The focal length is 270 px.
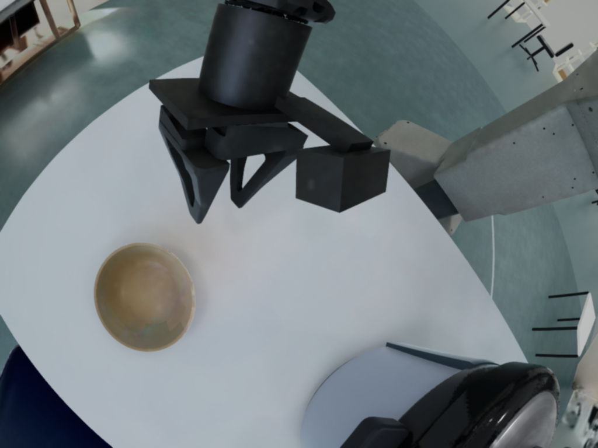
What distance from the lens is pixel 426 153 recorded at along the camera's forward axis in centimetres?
87.3

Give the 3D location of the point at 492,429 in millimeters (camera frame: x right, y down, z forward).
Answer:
(131, 139, 113)

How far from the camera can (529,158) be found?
38.9cm

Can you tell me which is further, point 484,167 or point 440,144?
point 440,144

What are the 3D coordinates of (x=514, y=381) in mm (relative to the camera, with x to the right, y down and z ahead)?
(165, 120, 137)

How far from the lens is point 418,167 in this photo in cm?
89.0

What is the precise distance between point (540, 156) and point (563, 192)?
94 millimetres

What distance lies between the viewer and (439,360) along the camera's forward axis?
0.25 metres

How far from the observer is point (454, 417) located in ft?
0.45

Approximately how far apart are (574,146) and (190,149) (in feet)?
1.90

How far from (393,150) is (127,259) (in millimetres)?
889

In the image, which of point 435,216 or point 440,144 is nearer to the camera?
point 435,216

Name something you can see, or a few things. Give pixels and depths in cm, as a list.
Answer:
- small brown bowl (138, 299): 27.8 cm

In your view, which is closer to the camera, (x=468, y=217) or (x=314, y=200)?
(x=314, y=200)

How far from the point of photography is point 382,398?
220 mm

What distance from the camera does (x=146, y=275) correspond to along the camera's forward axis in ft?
0.94

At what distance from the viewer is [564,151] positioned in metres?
0.32

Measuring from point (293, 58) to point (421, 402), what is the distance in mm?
266
